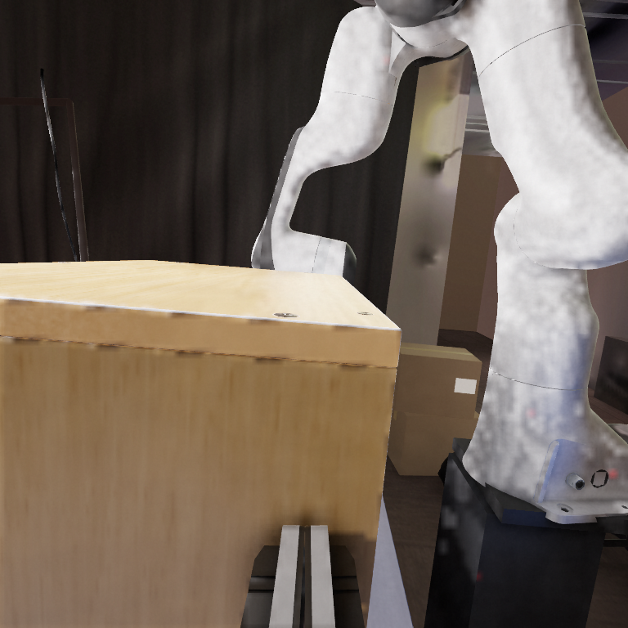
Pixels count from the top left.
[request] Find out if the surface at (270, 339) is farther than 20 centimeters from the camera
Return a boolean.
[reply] false
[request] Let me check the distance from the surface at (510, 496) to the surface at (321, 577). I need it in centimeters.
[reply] 45.2 centimeters
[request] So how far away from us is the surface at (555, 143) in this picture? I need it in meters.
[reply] 0.392 meters
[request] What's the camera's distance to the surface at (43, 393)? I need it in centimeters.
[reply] 11.1 centimeters
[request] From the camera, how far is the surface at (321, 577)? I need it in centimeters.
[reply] 9.5 centimeters
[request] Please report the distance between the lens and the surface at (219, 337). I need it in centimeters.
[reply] 10.8 centimeters
